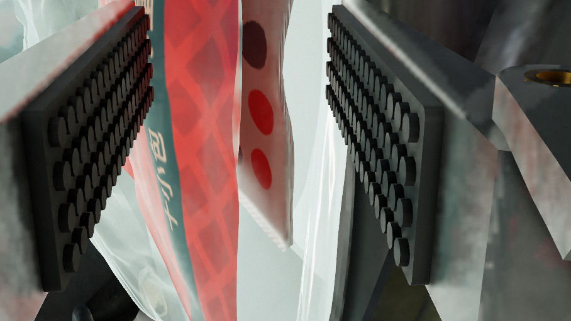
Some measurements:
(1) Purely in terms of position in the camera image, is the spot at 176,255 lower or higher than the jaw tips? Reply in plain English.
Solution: In the camera image, the spot at 176,255 appears lower than the jaw tips.
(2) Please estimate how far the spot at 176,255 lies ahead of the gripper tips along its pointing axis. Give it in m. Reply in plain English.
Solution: About 0.032 m, forward only.
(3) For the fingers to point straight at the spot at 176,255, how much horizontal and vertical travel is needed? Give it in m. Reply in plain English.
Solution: 0.018 m left and 0.063 m down, then it's aligned.
